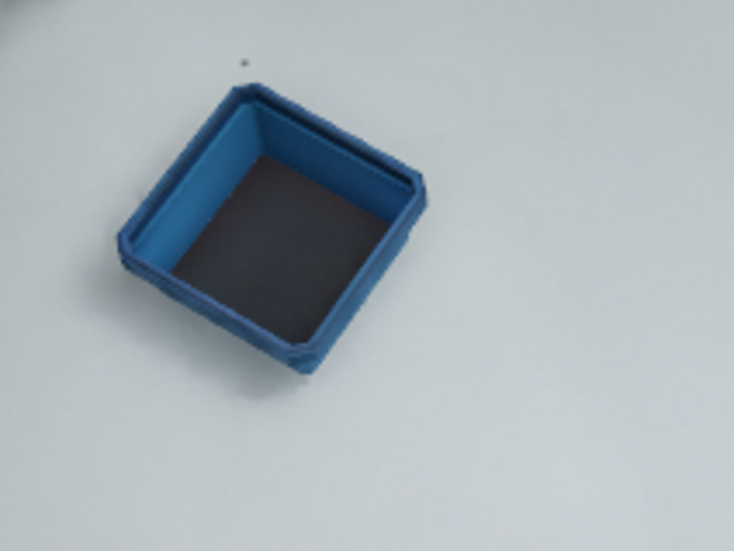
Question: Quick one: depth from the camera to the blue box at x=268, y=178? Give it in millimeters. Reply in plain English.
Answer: Along the camera's viewing axis, the blue box at x=268, y=178 is 889 millimeters out.

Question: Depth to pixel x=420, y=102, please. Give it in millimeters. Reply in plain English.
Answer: As far as I can tell, pixel x=420, y=102 is 905 millimeters from the camera.

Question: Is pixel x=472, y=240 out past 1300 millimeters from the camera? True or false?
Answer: false

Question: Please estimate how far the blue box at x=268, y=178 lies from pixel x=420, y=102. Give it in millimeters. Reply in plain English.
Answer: Taking depth into account, the blue box at x=268, y=178 and pixel x=420, y=102 are 91 millimeters apart.

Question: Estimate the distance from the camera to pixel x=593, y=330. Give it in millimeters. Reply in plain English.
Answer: The camera is separated from pixel x=593, y=330 by 847 millimeters.

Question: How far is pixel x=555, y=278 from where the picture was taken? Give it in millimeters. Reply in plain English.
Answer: In camera coordinates, pixel x=555, y=278 has a depth of 859 millimeters.

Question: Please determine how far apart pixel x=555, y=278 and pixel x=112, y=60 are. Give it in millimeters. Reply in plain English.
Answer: The real-world distance between pixel x=555, y=278 and pixel x=112, y=60 is approximately 265 millimeters.

